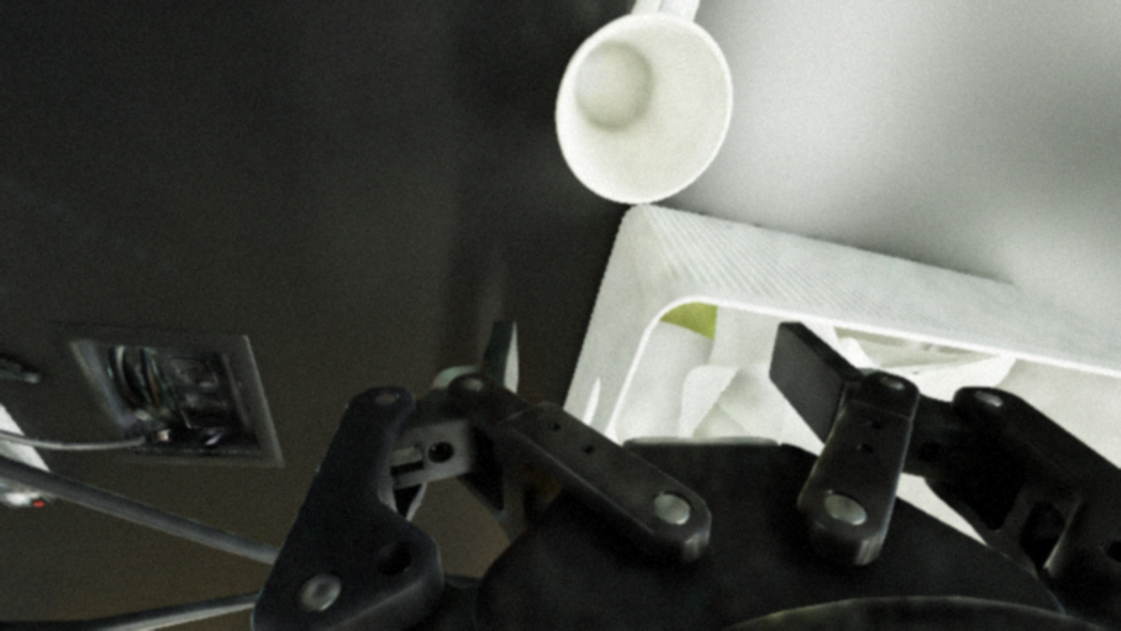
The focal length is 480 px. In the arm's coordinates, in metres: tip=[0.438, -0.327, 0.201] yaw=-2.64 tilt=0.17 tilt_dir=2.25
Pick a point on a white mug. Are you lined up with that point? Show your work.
White mug: at (670, 124)
Going straight down, the gripper lands at: (587, 169)
Error right in the image ~ 0.044 m
Error up in the image ~ 0.040 m
Image right, in the arm's axes = (cos(yaw), sin(yaw)) = (cos(-2.64), sin(-2.64)) = (-0.877, -0.481)
Image up, in the arm's axes = (-sin(yaw), cos(yaw)) = (0.481, -0.877)
Move = error right * image right + error up * image up = 0.044 * (-0.877, -0.481) + 0.040 * (0.481, -0.877) = (-0.019, -0.056) m
New position = tip + move = (0.438, -0.327) + (-0.019, -0.056) = (0.419, -0.383) m
Length of the move = sqrt((-0.019)**2 + (-0.056)**2) = 0.059 m
Lined up (within 0.02 m)? 0.059 >= 0.02, so no
